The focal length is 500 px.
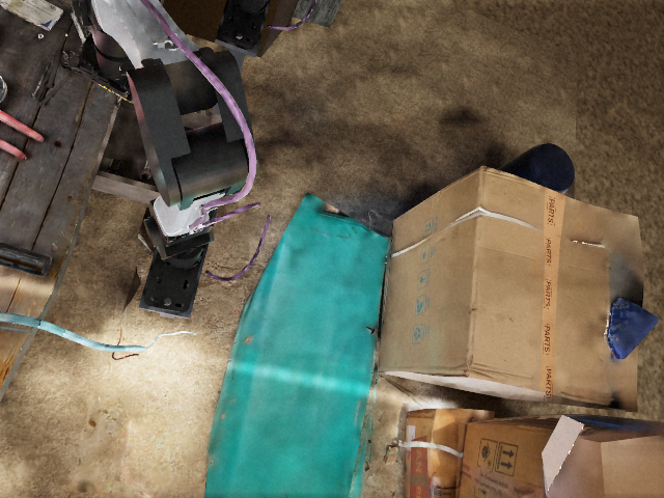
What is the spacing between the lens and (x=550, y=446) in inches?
44.59

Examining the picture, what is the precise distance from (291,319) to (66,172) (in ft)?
2.88

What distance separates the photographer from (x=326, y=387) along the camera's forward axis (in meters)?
1.54

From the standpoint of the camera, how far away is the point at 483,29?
223.5cm

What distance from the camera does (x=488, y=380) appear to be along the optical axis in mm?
1175

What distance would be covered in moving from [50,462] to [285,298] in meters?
0.76

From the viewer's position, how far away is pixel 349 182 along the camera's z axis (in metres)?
1.82

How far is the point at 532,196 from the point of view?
4.358 ft

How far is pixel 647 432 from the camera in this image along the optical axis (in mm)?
1135

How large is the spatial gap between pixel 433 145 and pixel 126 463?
4.970ft

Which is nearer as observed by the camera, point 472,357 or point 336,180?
point 472,357

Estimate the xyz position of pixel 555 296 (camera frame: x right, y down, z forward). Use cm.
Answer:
(57.5, 12.1, 129.2)

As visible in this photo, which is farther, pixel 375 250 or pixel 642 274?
pixel 375 250

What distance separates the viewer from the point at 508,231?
1273 mm

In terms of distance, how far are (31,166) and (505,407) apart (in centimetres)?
165.2

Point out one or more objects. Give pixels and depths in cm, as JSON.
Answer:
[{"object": "pale blue cable", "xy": [111, 348], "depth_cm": 82.0}, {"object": "teal board", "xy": [329, 268], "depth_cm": 159.9}, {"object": "large cardboard box", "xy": [498, 271], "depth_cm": 124.2}, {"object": "red handled pliers", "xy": [33, 135], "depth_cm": 78.7}]

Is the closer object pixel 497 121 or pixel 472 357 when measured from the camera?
pixel 472 357

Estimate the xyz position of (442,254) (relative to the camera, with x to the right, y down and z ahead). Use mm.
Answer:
(307, 16, 1396)
